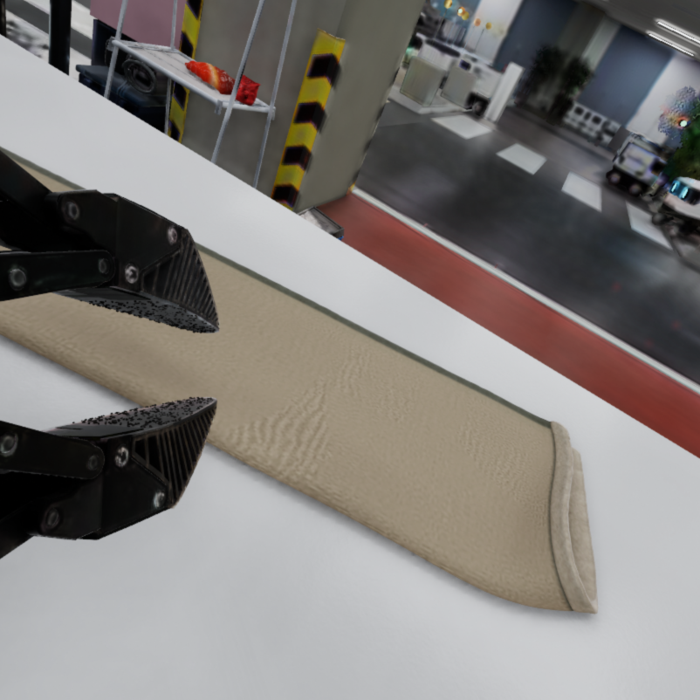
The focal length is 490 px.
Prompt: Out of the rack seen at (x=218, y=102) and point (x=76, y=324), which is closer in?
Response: Point (x=76, y=324) is nearer.

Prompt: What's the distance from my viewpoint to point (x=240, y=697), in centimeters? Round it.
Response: 19 centimeters from the camera.

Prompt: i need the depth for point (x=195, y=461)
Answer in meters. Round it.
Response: 0.18 meters, roughly.

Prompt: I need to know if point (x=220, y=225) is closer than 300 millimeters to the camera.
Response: no

